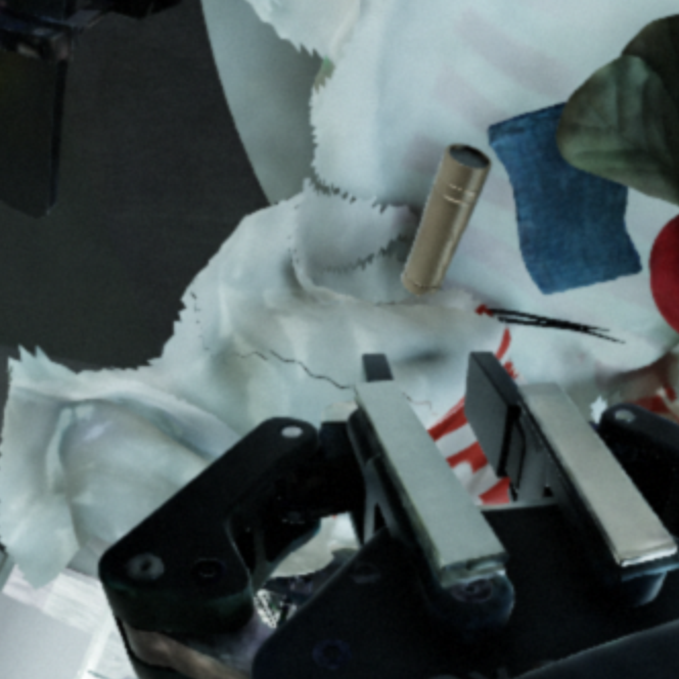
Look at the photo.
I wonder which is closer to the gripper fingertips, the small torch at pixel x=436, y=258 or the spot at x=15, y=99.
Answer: The small torch at pixel x=436, y=258.
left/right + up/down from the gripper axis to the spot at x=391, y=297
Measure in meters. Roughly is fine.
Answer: 0.02 m right and 0.04 m down.
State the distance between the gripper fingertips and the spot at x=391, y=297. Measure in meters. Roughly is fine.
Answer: Approximately 0.21 m.
